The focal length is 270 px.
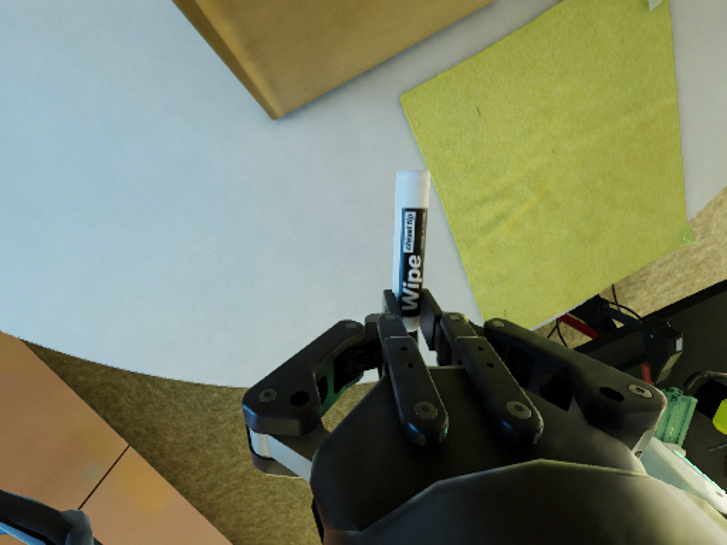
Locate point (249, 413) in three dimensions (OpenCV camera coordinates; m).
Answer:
(-0.033, 0.041, 0.078)

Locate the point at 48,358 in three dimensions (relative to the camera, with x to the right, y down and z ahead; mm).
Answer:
(-1234, 337, 1062)

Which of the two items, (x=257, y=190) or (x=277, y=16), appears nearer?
(x=277, y=16)

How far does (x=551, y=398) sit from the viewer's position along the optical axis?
107 mm

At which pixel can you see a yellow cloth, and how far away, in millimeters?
[531,195], 340 millimeters

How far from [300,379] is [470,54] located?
36.6 centimetres

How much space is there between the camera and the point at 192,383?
3.826 ft

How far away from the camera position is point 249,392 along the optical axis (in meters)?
0.083

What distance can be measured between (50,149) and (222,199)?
166mm

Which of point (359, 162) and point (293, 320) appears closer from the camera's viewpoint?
point (359, 162)

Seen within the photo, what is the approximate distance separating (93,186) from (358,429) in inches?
15.03

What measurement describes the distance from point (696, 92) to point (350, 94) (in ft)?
1.405

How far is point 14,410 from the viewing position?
0.929 m

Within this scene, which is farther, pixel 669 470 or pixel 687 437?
pixel 687 437

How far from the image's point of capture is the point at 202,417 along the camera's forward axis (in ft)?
4.006

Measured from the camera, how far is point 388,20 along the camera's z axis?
7.87 inches

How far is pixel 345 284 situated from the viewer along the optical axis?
1.157ft

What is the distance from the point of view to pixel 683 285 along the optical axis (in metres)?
1.322
